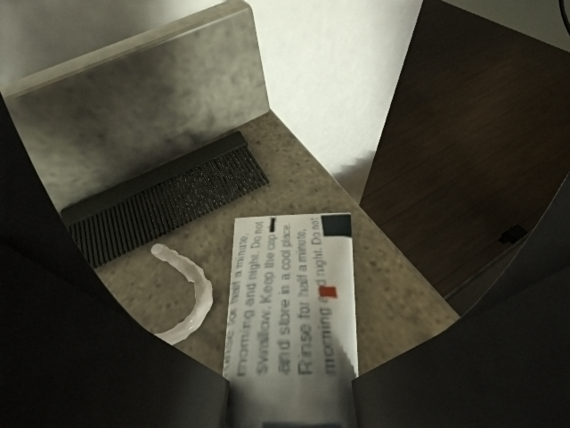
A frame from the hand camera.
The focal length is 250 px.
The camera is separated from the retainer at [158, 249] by 6.1 inches.
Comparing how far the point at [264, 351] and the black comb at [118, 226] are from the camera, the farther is the black comb at [118, 226].
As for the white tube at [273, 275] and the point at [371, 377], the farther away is the white tube at [273, 275].
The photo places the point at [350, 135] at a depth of 13.7 inches.
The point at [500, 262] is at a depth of 9.9 inches.
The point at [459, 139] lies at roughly 49.5 inches from the camera.
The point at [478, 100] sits 54.2 inches from the camera.
